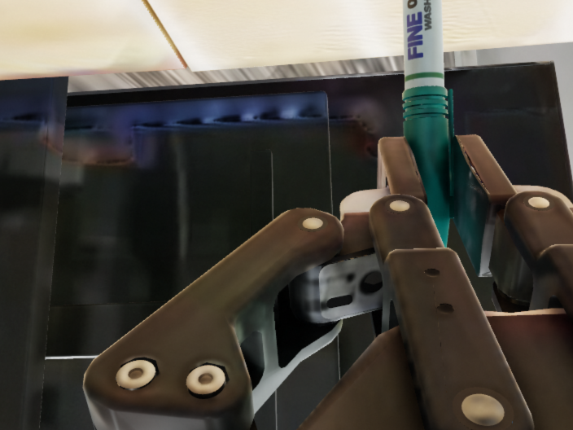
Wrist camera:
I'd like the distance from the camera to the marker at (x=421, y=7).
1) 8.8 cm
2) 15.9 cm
2)
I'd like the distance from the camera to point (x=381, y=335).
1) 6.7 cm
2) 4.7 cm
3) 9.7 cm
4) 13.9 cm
3)
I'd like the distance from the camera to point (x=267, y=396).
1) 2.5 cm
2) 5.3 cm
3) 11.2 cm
3)
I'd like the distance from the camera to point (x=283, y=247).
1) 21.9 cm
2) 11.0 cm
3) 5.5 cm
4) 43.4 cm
2)
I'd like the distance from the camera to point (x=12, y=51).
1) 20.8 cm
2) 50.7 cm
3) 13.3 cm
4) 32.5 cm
2)
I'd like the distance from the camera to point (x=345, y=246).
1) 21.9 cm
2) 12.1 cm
2)
